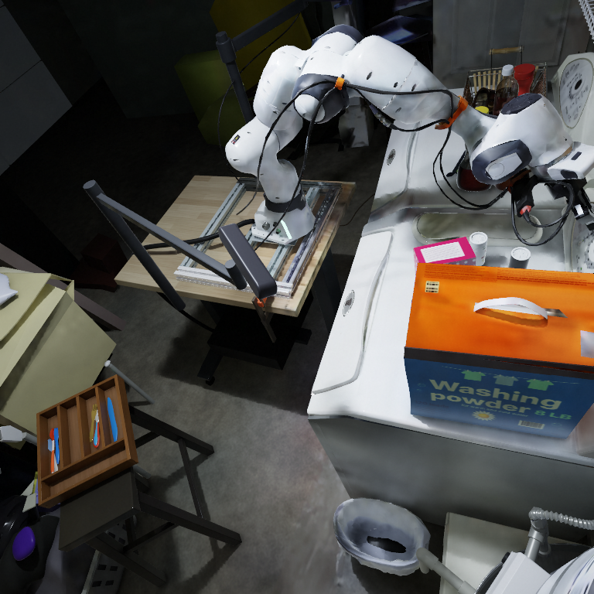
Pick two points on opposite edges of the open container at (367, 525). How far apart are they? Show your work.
True size ≈ 21.5 cm
Edges: (368, 566), (391, 503)
Size in the image = sqrt((391 - 368)^2 + (566 - 503)^2) = 67 px
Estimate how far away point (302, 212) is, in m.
1.346
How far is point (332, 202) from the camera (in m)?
1.499
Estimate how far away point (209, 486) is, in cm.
186.5
